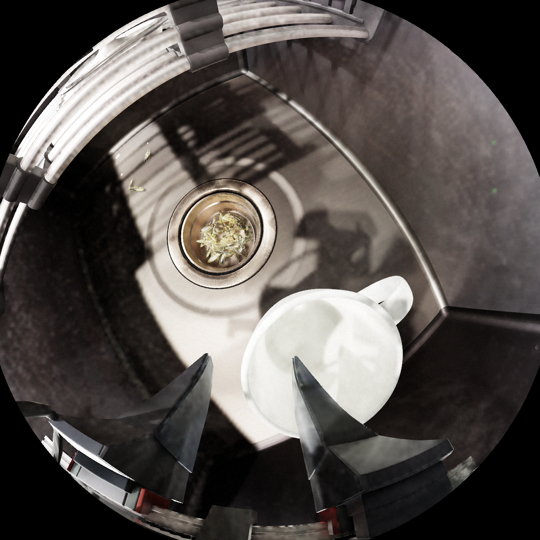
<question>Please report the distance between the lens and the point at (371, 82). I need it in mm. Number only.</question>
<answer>90</answer>
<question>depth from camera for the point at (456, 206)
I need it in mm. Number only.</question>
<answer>100</answer>
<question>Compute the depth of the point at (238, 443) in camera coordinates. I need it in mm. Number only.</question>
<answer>163</answer>
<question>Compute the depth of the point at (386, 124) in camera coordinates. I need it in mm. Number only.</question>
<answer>113</answer>
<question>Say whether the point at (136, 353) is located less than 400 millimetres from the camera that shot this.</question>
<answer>Yes</answer>
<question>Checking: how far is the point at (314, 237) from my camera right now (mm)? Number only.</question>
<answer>180</answer>
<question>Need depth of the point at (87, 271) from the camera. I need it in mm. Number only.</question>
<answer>180</answer>
